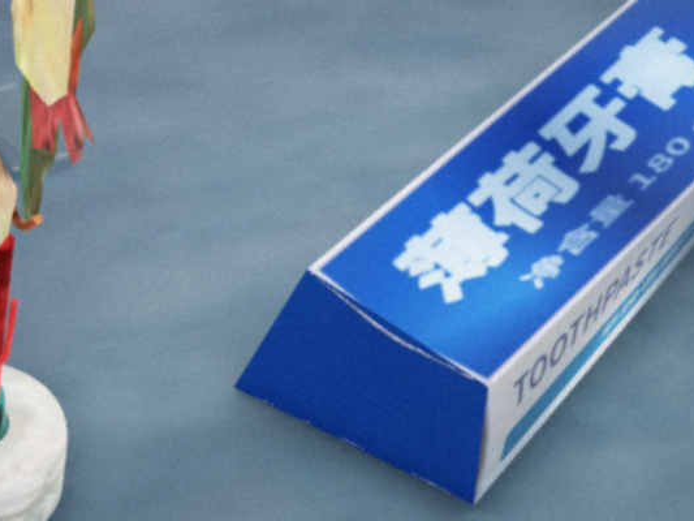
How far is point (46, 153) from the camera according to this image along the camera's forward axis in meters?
0.445

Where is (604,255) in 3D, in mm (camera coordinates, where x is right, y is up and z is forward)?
(55, 1, 526)

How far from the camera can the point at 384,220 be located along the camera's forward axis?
524 mm

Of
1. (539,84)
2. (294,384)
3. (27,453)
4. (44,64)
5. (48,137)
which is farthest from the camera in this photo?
(539,84)

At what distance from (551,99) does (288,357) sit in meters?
0.090

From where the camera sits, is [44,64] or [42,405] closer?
[44,64]

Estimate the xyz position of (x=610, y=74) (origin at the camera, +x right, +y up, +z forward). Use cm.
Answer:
(6.1, 4.3, 57.3)

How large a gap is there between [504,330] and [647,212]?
5.3 cm

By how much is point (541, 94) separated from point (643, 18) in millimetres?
42

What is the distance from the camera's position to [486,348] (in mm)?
500

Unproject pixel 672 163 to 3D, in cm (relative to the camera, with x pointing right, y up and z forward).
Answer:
(7.3, 2.2, 55.2)

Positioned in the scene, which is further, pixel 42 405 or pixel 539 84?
pixel 539 84

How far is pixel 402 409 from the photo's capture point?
51.7cm

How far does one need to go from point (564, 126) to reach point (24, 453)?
0.483 ft

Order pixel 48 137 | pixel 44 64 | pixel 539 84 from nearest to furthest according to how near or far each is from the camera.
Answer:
1. pixel 44 64
2. pixel 48 137
3. pixel 539 84

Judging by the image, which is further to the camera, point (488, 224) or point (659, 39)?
point (659, 39)

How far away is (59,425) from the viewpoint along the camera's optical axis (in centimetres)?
50.0

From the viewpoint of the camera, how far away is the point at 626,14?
59.0cm

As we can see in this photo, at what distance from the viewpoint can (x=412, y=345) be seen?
50.0 cm

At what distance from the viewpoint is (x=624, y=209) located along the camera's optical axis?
0.539 meters

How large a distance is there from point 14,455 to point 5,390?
0.71 inches

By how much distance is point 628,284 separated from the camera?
54.5cm

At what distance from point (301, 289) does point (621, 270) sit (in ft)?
0.233
